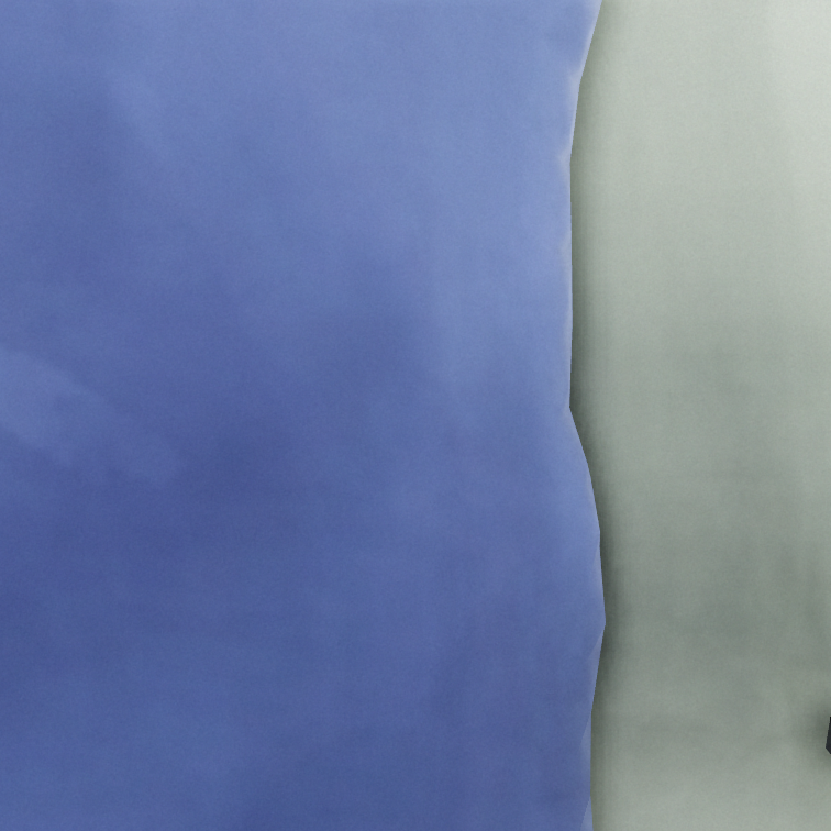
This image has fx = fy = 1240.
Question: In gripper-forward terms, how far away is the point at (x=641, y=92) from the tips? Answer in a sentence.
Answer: The approach-axis offset between the TCP and the point at (x=641, y=92) is 1.0 in.

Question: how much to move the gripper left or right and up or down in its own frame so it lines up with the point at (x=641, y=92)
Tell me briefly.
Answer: Shift 1.0 in right and 1.1 in up.

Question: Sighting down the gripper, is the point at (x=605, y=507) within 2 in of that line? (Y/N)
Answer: Y

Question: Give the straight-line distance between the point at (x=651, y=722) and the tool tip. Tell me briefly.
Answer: Distance from the fingertips to the point at (x=651, y=722): 1.1 in.

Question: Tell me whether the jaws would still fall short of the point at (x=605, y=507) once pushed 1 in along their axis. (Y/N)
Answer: N

